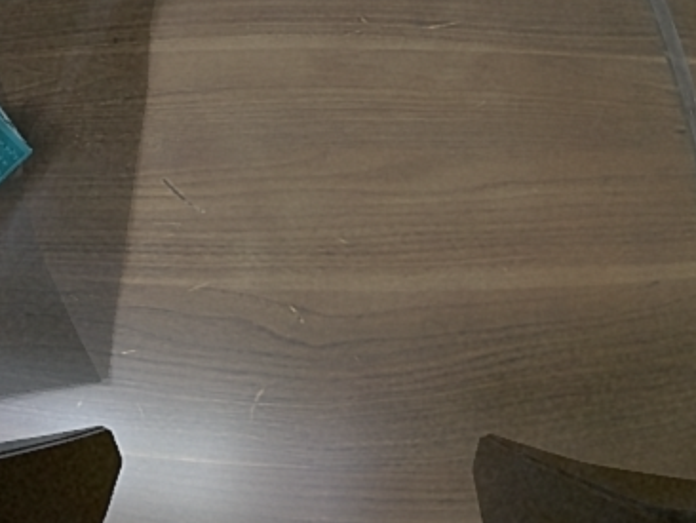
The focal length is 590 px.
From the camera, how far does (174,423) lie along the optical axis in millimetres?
335

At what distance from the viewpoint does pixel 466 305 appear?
0.355 meters

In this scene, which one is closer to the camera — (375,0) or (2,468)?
(2,468)

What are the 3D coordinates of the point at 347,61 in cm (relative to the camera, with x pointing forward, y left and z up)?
(40.0, 0.0, 14.0)

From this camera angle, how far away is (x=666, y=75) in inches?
15.82

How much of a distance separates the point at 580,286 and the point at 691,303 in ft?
0.276

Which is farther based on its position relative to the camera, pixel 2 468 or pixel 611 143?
pixel 611 143

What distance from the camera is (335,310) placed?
354 mm

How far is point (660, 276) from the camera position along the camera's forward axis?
360mm

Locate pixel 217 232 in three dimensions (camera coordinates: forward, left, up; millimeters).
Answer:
(366, 82, 17)

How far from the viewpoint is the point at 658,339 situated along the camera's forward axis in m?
0.349

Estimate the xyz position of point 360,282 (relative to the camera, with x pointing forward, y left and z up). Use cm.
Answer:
(35.9, -0.7, -1.3)

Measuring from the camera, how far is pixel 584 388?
0.342 metres

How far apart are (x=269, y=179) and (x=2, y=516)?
318 mm

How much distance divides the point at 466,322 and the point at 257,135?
18.1 cm

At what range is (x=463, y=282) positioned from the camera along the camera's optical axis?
1.178ft

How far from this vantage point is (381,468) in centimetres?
33.0

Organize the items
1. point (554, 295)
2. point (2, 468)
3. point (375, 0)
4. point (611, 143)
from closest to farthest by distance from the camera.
1. point (2, 468)
2. point (554, 295)
3. point (611, 143)
4. point (375, 0)

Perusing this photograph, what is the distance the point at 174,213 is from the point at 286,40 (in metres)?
0.150

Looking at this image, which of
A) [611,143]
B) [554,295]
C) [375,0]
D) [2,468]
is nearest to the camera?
[2,468]

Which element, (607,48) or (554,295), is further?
(607,48)

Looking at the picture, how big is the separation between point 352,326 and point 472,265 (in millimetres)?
82

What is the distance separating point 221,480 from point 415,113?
0.265 m
